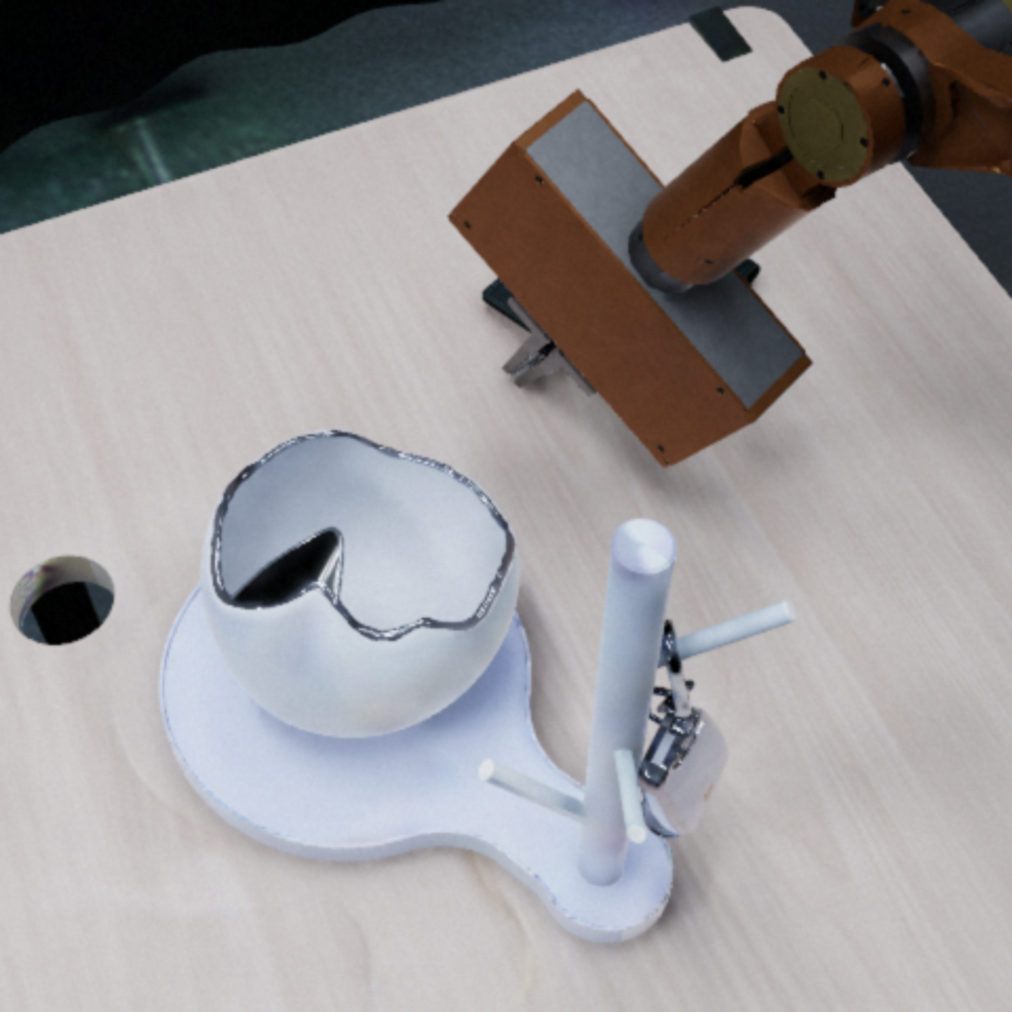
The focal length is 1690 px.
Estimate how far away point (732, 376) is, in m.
0.715
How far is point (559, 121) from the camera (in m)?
0.716
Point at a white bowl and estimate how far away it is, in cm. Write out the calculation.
Location: (317, 608)
Endpoints: (204, 539), (503, 639)
Size in the image = sqrt((503 - 204)^2 + (639 - 539)^2) = 315 px
Physical size: about 13.0 cm
Distance = focal length * physical size / size in the image = 1690 * 13.0 / 315 = 69.7 cm
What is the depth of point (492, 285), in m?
0.891
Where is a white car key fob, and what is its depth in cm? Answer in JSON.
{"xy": [679, 745], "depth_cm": 59.4}
